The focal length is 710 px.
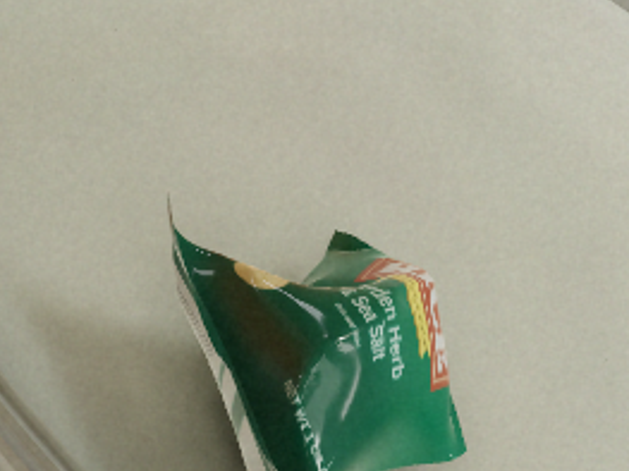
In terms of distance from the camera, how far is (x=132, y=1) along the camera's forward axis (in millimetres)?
498

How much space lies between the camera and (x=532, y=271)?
17.15 inches

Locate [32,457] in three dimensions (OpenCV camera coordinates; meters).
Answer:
(-0.102, 0.082, 0.236)

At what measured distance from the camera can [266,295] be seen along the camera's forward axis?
0.237m

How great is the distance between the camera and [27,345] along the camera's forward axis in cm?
27.1

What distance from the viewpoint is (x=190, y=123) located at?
1.364 feet

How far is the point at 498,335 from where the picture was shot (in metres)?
0.380

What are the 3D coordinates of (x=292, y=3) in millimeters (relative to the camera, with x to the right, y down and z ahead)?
(-18, -200, 592)

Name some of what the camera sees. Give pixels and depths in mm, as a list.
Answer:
- green chip bag (309, 383): 220 mm

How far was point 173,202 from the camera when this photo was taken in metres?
0.363

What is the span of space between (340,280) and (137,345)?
90 millimetres

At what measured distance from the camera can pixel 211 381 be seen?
294mm

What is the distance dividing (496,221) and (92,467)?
311mm

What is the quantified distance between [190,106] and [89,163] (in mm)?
91

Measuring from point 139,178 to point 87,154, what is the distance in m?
0.032
